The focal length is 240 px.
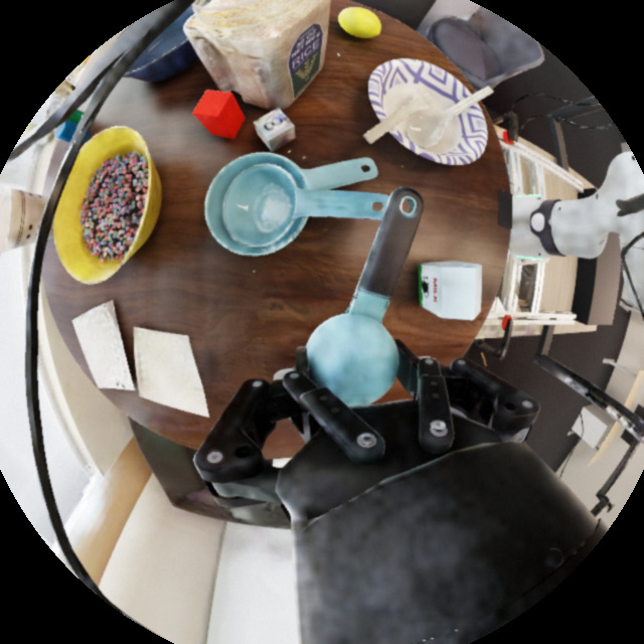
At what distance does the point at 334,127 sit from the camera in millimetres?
206

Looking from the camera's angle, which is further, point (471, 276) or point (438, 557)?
point (471, 276)

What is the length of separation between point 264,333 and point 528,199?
23.33 inches

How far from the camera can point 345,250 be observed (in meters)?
0.249

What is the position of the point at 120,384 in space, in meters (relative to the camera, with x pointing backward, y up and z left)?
(-0.274, -0.096, 0.308)

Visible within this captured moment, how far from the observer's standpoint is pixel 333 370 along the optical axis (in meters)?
0.132

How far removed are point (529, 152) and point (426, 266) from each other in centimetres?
63.3

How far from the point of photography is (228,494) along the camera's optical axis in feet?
0.215

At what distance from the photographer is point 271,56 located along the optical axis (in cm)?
10.2

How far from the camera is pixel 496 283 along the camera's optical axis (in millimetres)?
267

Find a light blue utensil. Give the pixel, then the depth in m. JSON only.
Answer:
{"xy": [367, 371], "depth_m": 0.133}

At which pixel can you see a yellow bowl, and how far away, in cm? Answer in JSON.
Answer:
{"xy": [93, 266], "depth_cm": 19.4}

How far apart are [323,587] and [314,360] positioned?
11.8cm

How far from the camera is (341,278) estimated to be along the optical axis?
25.8 centimetres

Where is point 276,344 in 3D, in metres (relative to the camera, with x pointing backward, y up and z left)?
(-0.277, -0.026, 0.053)

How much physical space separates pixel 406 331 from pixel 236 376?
0.704 ft

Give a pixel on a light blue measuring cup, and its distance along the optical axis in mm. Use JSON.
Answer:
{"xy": [268, 218], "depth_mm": 221}

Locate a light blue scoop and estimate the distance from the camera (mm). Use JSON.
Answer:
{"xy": [341, 171], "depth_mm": 183}

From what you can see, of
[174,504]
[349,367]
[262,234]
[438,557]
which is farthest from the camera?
[174,504]

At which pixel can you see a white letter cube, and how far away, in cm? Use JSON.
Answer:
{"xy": [274, 136], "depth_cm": 18.0}

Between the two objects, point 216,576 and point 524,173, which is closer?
point 524,173

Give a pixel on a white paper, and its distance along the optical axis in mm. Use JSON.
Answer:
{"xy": [104, 348], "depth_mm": 264}

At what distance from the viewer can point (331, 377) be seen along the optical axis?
0.436 ft
